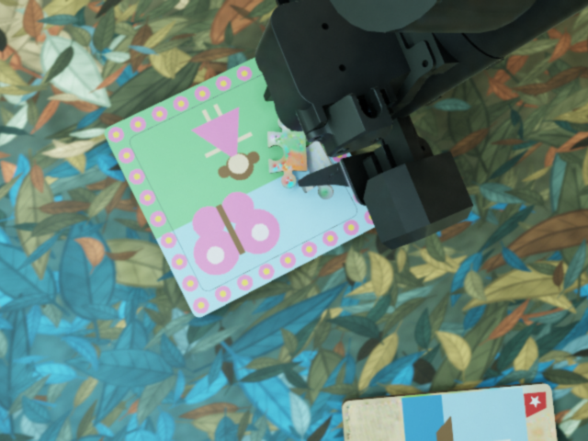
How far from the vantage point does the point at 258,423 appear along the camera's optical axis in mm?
354

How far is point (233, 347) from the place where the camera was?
35.9cm

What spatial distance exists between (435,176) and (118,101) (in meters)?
0.233

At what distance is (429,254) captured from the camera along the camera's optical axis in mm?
367

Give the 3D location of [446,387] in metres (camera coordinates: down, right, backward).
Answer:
(0.116, 0.107, -0.358)

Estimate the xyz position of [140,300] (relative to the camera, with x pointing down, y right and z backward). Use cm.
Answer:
(5.5, -10.5, -35.9)

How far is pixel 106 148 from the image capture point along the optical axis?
0.371m

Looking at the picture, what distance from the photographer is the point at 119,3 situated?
0.382m

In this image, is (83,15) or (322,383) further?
(83,15)

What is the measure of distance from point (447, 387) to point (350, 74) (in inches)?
9.38

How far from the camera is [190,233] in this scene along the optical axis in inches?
14.19

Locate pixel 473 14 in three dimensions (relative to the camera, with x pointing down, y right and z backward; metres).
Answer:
(-0.066, 0.058, -0.164)

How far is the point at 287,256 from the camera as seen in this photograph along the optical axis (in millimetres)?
360

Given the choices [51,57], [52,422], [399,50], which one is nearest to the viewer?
[399,50]

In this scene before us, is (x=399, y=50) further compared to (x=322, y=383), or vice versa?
(x=322, y=383)

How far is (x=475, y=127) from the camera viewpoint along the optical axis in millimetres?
376

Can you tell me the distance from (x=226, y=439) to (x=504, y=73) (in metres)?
0.329

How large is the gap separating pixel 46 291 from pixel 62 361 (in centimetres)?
4.8

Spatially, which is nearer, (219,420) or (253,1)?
(219,420)

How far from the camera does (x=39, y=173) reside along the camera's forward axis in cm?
36.8

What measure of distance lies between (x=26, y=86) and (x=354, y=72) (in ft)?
0.863

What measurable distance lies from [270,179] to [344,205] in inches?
2.18

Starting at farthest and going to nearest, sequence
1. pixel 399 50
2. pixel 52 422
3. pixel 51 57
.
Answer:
pixel 51 57, pixel 52 422, pixel 399 50
